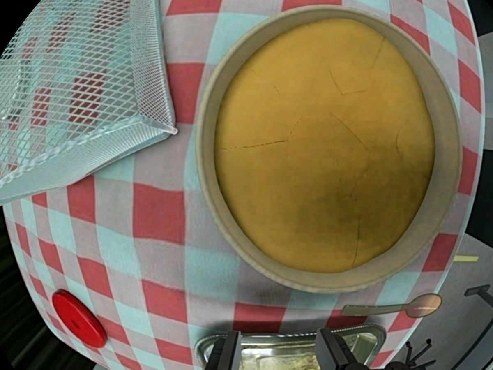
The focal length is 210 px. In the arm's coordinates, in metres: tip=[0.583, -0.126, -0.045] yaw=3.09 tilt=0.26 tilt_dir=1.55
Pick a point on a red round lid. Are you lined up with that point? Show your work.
Red round lid: pixel (68, 308)
Spot straight below the gripper: (275, 299)
Offset right in the picture ≈ -0.247 m
Offset up in the picture ≈ -0.054 m
Picture right, in the arm's axes = (cos(yaw), sin(yaw)) = (cos(3.09), sin(3.09)) = (-0.999, 0.052)
Picture up, in the arm's axes = (-sin(yaw), cos(yaw)) = (-0.052, -0.999)
Move = offset right · picture right + offset up · picture up = -0.247 · (-0.999, 0.052) + (-0.054) · (-0.052, -0.999) = (0.250, 0.041) m
Goal = tip + move = (0.583, -0.126) + (0.250, 0.041) = (0.833, -0.085) m
Distance to move = √(0.250² + 0.041²) = 0.253 m
Lined up (within 0.02 m)? 0.253 ≥ 0.02, so no
